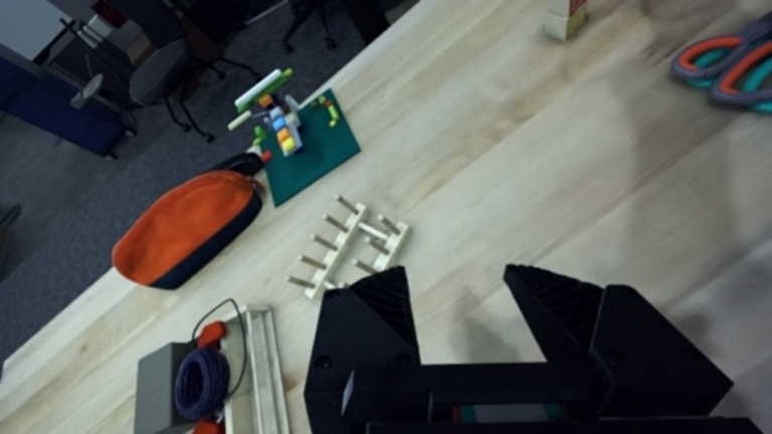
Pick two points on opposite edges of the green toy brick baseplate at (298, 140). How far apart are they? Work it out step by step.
Real span ~ 15.7 cm
Edge pixels: (263, 79), (320, 178)
Span in the image = sqrt((320 - 263)**2 + (178 - 79)**2) = 114 px
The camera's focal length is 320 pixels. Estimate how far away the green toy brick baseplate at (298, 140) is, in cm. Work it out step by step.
Distance = focal length * real span / span in the image = 320 * 15.7 / 114 = 44.1 cm
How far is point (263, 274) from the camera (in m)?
0.459
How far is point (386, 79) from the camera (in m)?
0.505
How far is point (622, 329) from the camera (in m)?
0.131
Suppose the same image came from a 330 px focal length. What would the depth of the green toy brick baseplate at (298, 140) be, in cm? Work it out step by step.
Distance = focal length * real span / span in the image = 330 * 15.7 / 114 = 45.4 cm
